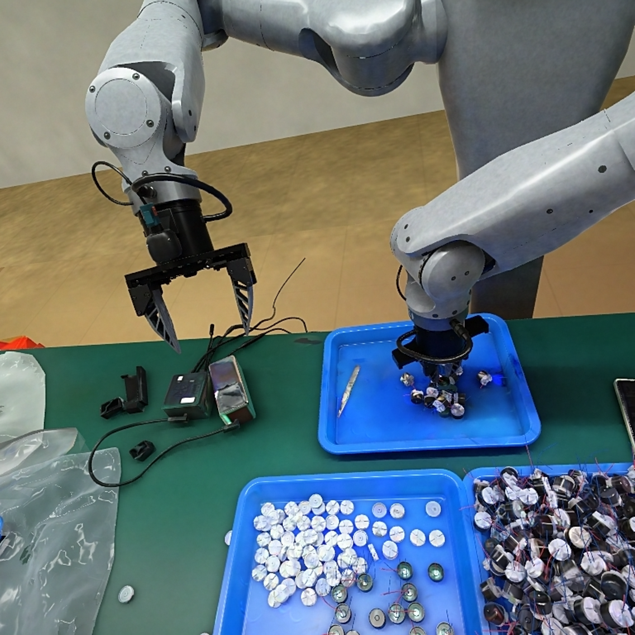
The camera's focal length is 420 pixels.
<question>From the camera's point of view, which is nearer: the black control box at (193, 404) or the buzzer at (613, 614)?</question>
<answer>The buzzer.</answer>
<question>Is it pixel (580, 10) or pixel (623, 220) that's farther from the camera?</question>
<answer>Pixel (623, 220).</answer>
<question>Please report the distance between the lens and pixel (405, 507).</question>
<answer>Approx. 59.4 centimeters.</answer>
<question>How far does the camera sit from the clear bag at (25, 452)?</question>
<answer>Approx. 50.6 centimeters.</answer>
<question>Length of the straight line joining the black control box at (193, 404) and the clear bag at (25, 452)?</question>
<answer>Approx. 28.0 centimeters.</answer>
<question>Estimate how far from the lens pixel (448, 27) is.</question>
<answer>Approx. 50.8 centimeters.</answer>
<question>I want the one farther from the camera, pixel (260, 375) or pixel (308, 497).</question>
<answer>Pixel (260, 375).</answer>
